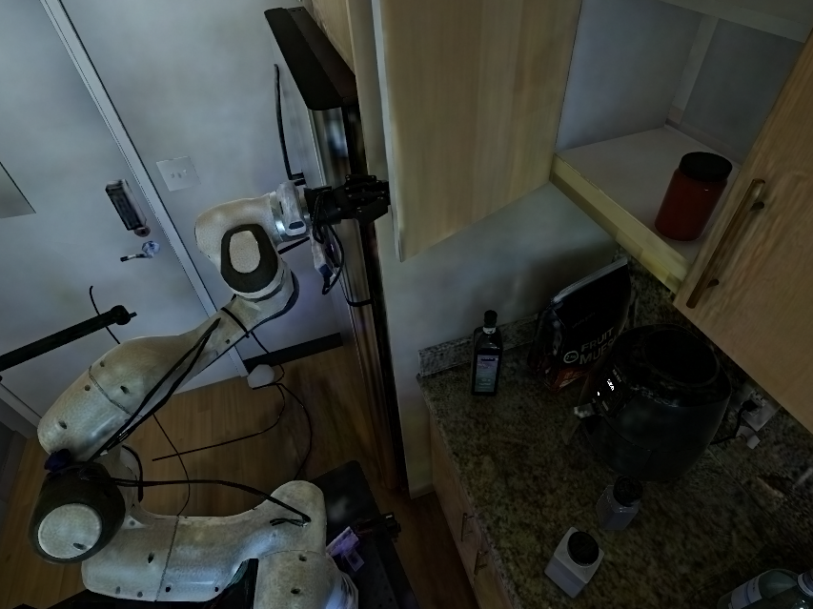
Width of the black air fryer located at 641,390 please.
Approximately 25.3 centimeters.

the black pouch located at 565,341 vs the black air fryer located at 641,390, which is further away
The black pouch.

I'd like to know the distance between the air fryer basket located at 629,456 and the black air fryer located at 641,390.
Approximately 19.6 centimeters.

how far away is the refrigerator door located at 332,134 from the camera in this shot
Approximately 81.4 centimeters.

